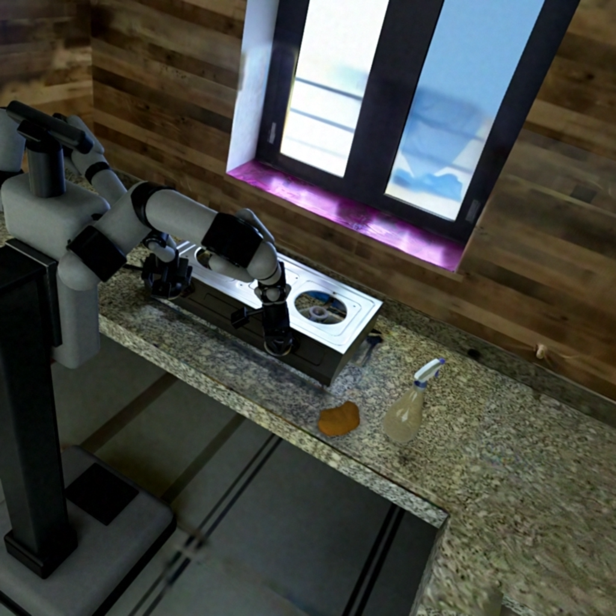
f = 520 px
lens-to-translucent spray bottle seen at (410, 412) distance: 1.33 m
Distance (the translucent spray bottle seen at (410, 412), the spot at (239, 7)): 1.26 m
sensor-to-spot at (8, 225) distance: 1.05 m
depth difference (the spot at (239, 7) farther than the spot at (41, 421)): 0.33 m
excess range of the spot at (305, 178) relative to the spot at (33, 280): 0.93 m
camera range to the spot at (315, 131): 1.85 m
direct distance the spot at (33, 280)–the spot at (315, 131): 1.15 m
distance between the spot at (305, 178) and the spot at (41, 421): 1.20 m
